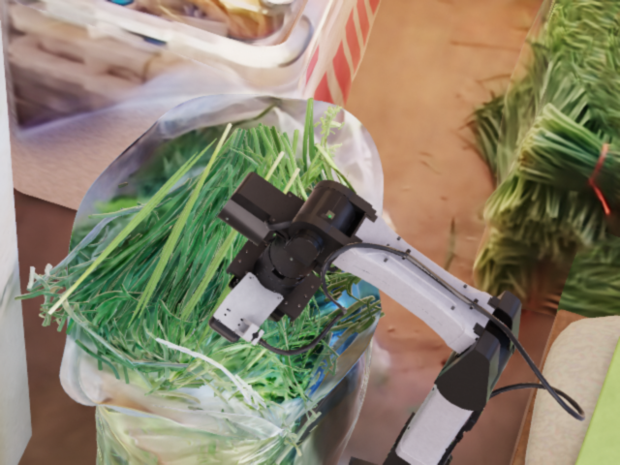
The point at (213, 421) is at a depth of 2.39 m.
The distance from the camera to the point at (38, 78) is 2.92 m.
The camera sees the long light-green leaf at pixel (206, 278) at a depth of 2.46 m.
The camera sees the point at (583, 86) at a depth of 2.98 m.
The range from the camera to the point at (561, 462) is 2.61 m.
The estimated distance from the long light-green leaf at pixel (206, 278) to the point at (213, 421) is 0.19 m.
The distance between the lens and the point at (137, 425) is 2.44 m.
